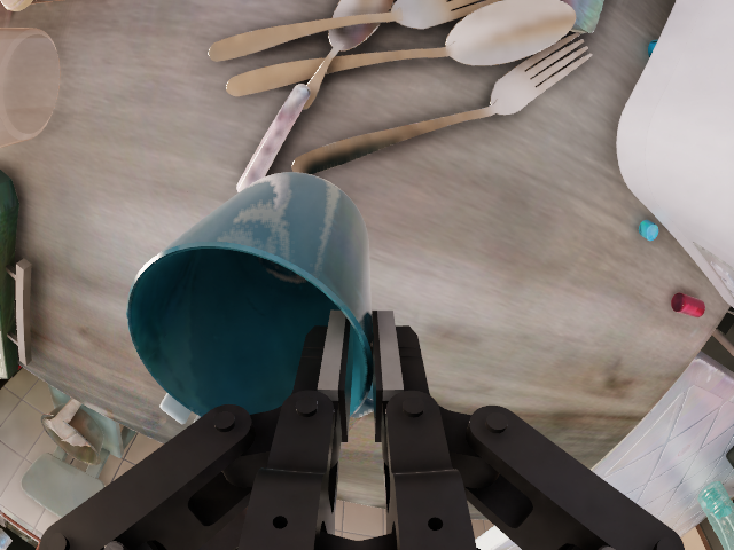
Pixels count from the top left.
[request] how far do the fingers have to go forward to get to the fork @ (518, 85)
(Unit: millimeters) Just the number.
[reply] 129
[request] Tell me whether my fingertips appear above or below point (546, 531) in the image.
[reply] above
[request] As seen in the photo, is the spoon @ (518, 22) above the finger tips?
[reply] yes
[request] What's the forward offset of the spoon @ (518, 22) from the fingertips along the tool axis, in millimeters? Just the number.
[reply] 124
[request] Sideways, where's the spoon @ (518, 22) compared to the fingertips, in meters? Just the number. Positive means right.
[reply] 0.09
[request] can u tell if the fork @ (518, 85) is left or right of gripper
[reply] right
